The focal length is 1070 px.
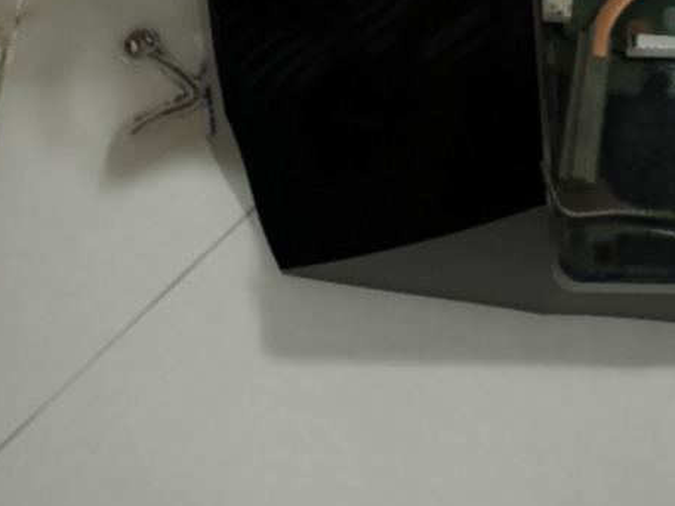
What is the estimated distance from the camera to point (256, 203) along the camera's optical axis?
60.1 cm

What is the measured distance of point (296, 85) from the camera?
1.883ft

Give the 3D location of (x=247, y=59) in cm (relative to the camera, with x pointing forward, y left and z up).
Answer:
(60.5, 5.0, 10.9)

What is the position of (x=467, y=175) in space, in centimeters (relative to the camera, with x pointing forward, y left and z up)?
(46.8, -5.7, 3.4)

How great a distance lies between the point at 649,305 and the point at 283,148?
21.1 cm

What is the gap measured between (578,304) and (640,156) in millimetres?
186

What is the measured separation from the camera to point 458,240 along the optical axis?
490 mm

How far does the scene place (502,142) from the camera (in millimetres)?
445

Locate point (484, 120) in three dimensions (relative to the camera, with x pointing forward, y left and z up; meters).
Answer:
(0.451, -0.063, 0.056)

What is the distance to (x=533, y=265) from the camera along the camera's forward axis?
505 mm

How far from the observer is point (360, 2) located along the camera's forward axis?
549 millimetres

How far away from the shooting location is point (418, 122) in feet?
1.628

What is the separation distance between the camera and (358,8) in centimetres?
54.9

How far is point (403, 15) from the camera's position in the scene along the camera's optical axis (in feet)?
1.676
